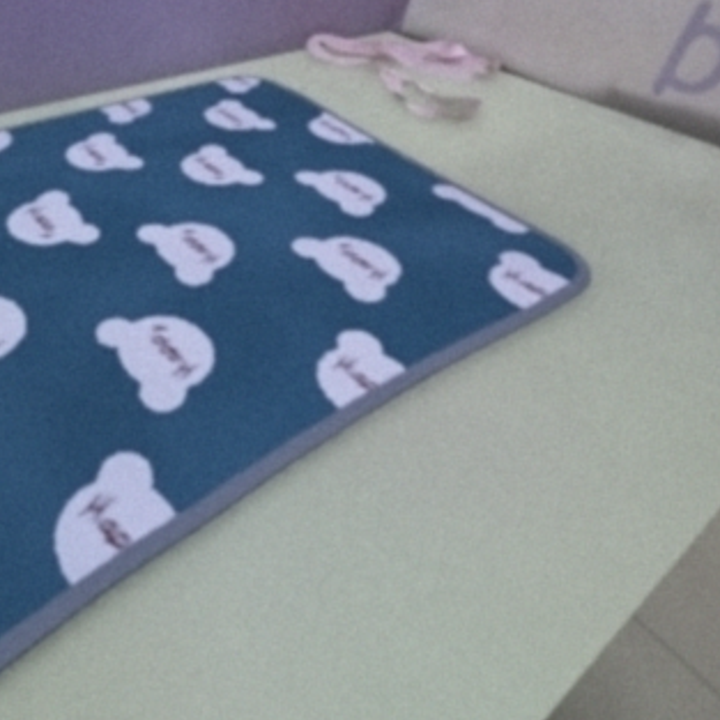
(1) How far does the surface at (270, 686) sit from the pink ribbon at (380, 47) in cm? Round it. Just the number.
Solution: 70
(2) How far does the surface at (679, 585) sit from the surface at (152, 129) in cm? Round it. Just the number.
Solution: 111
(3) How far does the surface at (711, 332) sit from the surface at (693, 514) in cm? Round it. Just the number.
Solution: 15
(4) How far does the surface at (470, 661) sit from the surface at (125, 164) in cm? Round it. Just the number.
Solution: 39
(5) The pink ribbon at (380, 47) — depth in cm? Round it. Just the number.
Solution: 72
